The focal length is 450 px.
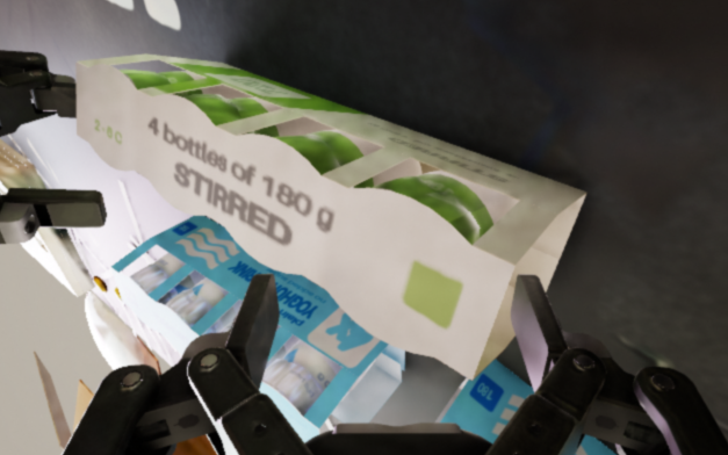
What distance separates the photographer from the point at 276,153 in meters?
0.179

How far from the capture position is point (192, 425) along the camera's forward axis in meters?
0.126

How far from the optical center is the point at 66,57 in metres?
0.511

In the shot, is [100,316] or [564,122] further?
[100,316]

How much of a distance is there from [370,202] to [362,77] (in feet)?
0.419

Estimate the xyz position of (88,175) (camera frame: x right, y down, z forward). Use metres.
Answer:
(-0.399, -0.076, 0.669)

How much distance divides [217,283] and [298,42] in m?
0.221

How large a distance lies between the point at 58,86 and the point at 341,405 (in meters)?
0.296

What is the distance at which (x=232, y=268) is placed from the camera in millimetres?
412

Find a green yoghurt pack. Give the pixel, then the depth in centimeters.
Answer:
(328, 167), 18.4 centimeters

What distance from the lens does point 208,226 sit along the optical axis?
18.41 inches

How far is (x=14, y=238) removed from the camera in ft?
0.709

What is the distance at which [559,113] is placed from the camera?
0.640 feet

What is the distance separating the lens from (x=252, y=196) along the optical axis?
19.3 centimetres

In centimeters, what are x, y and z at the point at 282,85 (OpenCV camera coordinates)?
(-5.4, -9.5, 29.6)

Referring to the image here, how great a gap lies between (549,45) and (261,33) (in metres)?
0.189

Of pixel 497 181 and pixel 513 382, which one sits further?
pixel 513 382

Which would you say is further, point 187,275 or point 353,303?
point 187,275
